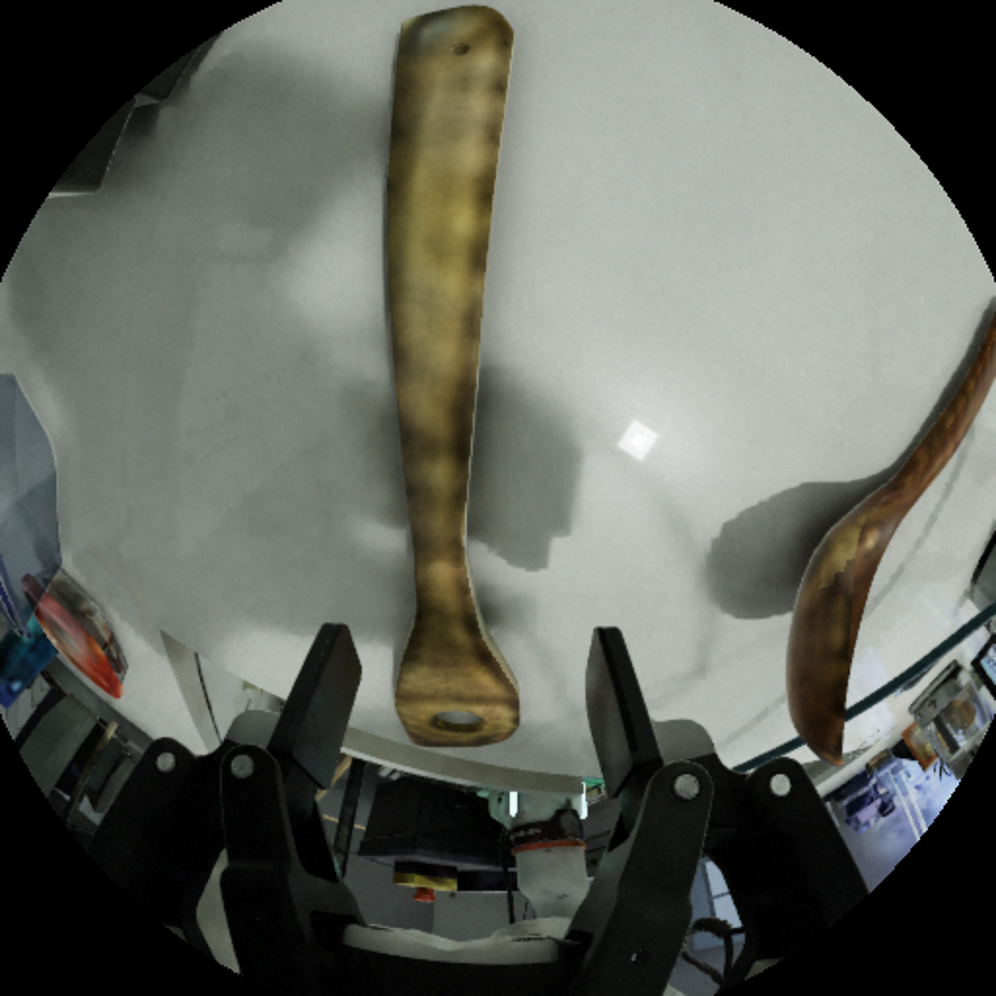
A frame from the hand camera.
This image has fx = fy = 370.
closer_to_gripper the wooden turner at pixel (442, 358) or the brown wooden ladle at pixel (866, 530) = The wooden turner
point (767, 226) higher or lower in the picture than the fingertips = Higher
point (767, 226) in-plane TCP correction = Right by 82 millimetres; up by 113 millimetres
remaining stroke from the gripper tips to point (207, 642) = 30 millimetres
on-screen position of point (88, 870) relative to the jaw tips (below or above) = Below
